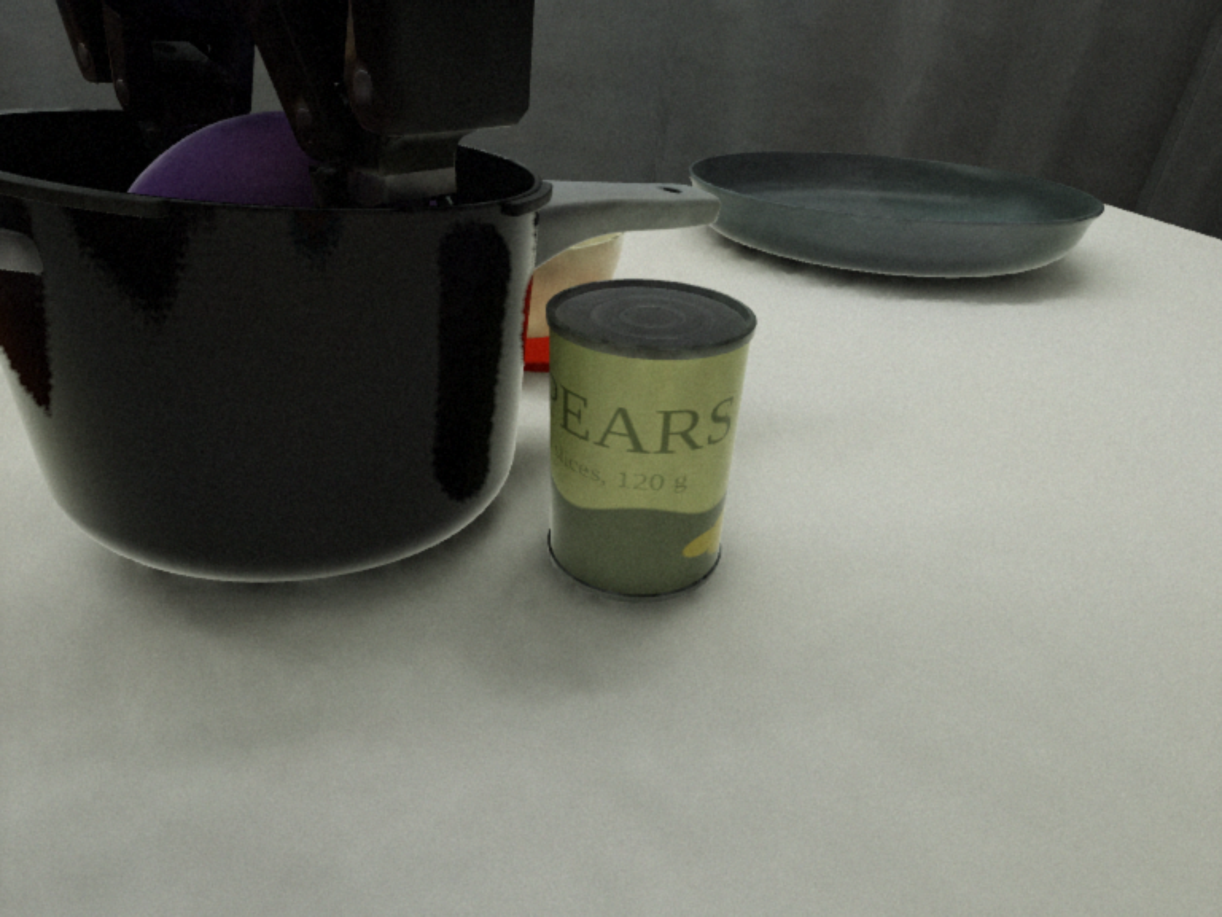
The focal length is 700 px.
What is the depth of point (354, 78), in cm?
10.3
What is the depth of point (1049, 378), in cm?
28.3
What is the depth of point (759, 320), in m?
0.328
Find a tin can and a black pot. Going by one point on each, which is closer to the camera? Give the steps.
Tin can: at (624, 513), depth: about 14.8 cm
Black pot: at (185, 339), depth: about 11.4 cm
Comparison: 11.4 < 14.8
Closer to the camera: black pot
